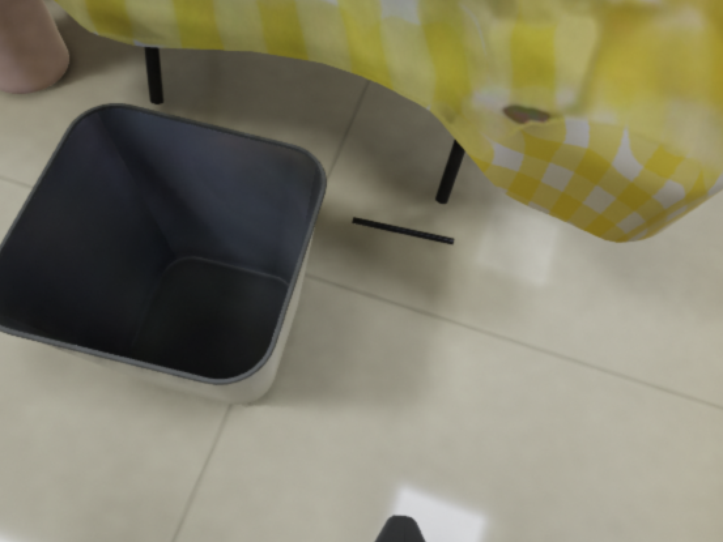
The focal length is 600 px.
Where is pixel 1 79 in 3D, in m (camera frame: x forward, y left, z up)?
(0.826, 0.483, 0.258)

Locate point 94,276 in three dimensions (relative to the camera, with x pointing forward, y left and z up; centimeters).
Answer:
(61.9, 27.1, -0.5)

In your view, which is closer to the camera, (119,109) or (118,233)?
(119,109)

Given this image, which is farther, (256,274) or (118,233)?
(256,274)

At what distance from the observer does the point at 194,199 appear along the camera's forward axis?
657 millimetres

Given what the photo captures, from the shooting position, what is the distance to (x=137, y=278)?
27.56 inches

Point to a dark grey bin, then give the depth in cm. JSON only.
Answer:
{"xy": [96, 252], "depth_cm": 61.3}

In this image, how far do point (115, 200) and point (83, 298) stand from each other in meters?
0.105

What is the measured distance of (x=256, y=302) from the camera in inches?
29.17

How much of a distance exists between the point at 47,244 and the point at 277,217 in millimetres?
218

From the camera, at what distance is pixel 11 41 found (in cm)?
77.5

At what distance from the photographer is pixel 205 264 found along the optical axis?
75.9 cm

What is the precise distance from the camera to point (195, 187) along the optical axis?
638mm

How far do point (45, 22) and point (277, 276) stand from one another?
457 millimetres

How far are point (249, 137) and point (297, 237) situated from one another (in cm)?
14.1

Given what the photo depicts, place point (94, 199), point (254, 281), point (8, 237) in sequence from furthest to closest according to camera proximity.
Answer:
1. point (254, 281)
2. point (94, 199)
3. point (8, 237)

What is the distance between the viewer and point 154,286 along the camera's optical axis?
0.739m

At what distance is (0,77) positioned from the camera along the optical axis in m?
0.823
